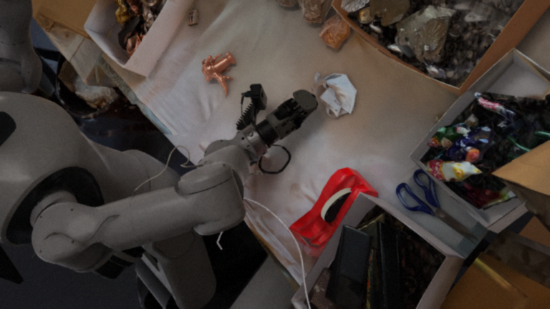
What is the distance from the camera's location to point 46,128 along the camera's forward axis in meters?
1.364

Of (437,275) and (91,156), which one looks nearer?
(437,275)

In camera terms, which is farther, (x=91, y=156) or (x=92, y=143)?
(x=92, y=143)

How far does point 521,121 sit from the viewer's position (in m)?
1.287

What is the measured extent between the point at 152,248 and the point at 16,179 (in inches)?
20.78

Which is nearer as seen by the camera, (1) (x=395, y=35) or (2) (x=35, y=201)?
(2) (x=35, y=201)

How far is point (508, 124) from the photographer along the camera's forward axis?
4.198 ft

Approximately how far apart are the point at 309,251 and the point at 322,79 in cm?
39.4

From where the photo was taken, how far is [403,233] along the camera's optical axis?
1387 millimetres

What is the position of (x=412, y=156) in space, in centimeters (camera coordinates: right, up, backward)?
(27.9, -0.4, -139.8)

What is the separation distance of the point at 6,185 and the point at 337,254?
662 mm

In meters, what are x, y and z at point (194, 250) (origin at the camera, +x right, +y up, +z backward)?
(-0.221, -0.264, -1.895)

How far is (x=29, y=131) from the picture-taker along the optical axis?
134.2 centimetres

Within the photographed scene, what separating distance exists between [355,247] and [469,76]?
0.406m

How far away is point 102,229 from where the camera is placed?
1.246 metres

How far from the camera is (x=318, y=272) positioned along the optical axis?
148.4cm

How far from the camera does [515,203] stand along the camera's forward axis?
52.85 inches
